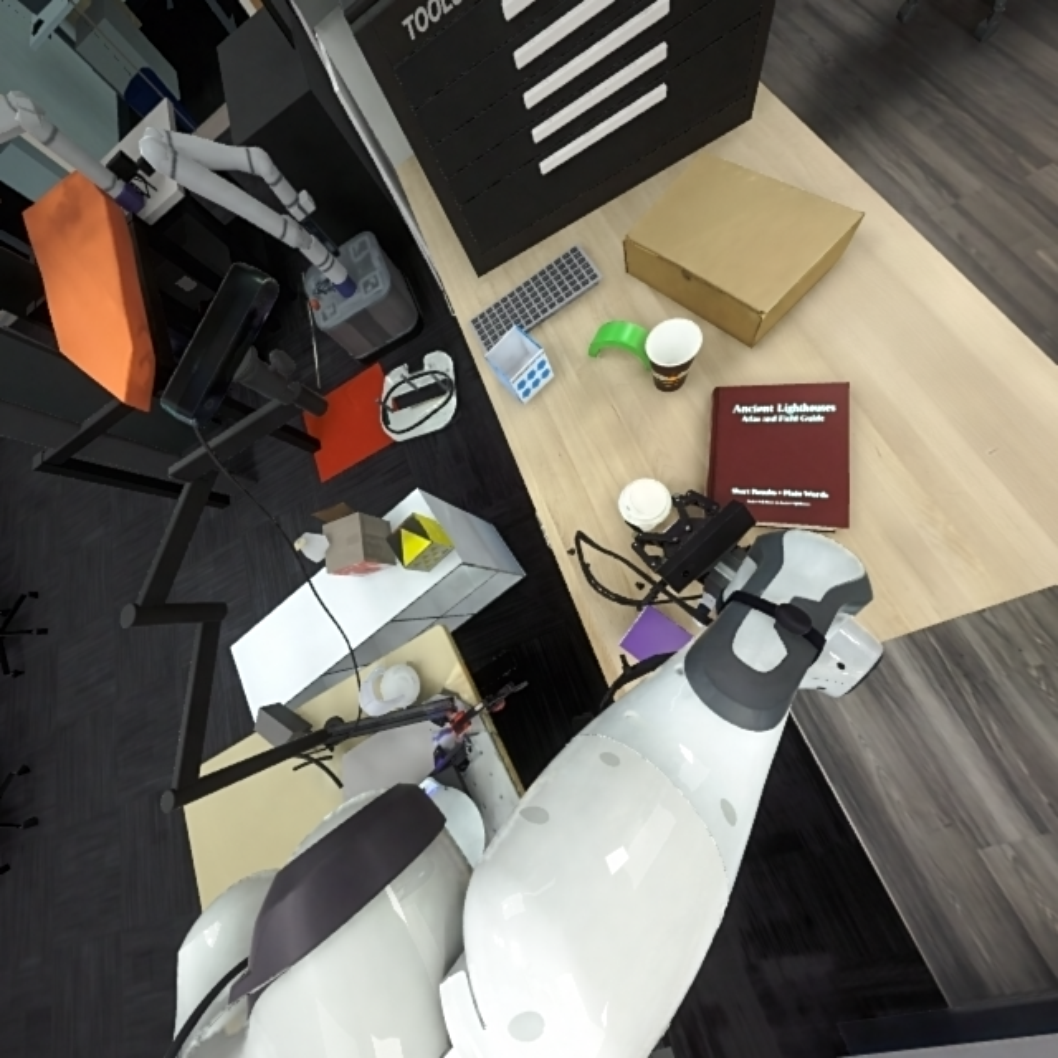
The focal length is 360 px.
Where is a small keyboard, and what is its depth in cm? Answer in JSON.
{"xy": [552, 296], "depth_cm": 81.2}
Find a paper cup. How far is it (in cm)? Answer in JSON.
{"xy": [678, 357], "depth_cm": 70.0}
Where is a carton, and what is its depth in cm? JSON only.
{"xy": [359, 534], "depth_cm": 103.8}
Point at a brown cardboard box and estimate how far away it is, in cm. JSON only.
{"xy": [729, 237], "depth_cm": 64.4}
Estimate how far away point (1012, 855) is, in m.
1.049
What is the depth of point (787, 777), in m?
1.236
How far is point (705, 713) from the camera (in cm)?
22.0
